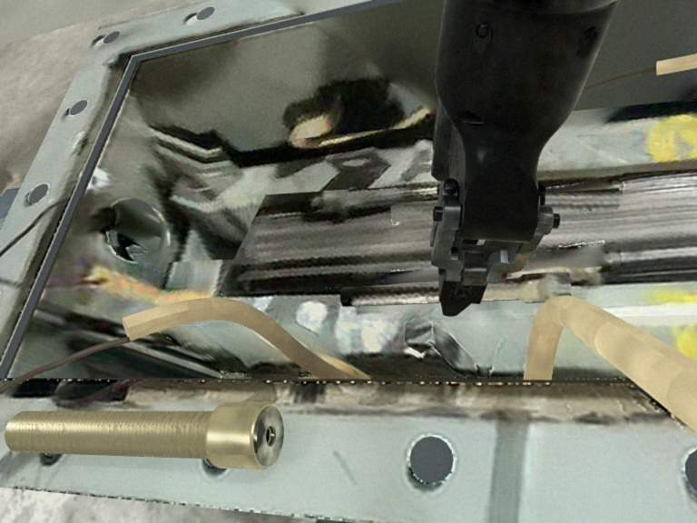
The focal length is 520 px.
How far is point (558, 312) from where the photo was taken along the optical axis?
0.539 ft

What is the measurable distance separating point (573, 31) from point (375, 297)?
7.41 inches

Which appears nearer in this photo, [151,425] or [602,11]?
[602,11]

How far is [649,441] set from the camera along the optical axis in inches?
6.18

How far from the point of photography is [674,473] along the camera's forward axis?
0.496 feet

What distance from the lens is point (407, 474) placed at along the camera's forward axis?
173mm

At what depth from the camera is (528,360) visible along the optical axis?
0.676 feet

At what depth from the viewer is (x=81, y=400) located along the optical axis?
23.0cm

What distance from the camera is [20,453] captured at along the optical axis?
0.226m

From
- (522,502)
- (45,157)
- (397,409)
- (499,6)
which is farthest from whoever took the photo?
(45,157)

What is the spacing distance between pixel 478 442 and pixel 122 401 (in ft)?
0.494

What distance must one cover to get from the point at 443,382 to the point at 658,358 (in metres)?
0.091

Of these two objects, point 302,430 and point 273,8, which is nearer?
point 302,430

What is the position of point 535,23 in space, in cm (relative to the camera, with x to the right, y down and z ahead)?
(4.9, -6.2, 13.5)

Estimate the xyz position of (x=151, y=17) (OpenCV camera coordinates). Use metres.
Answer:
(-0.147, -0.182, 0.385)

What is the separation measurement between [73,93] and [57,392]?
0.753 ft

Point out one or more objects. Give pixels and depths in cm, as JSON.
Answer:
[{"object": "beige bent tube", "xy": [617, 339], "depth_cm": 11.9}, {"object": "brass stud", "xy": [181, 432], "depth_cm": 18.5}]

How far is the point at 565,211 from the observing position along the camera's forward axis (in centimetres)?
29.2
